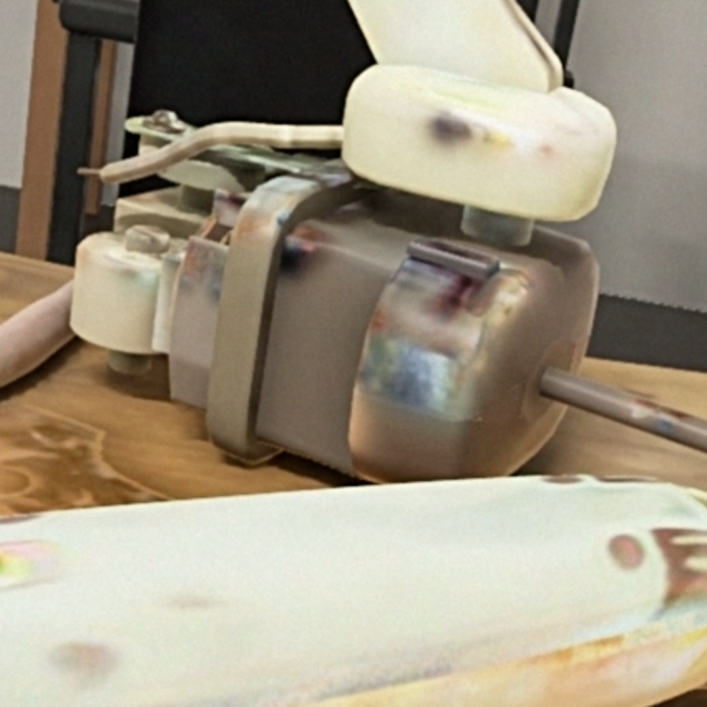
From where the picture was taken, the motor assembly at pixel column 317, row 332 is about 434mm away.
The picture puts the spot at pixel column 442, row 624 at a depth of 300mm.
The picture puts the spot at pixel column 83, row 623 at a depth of 272mm.
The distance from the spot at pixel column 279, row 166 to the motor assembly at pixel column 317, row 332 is 57mm.
